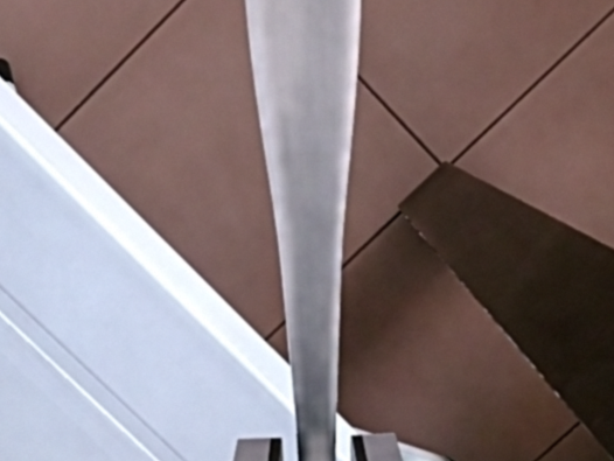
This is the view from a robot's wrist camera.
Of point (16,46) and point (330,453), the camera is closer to point (330,453).
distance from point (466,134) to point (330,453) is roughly 89.2 cm
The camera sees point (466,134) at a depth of 101.6 cm.
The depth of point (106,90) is 100.5 cm.
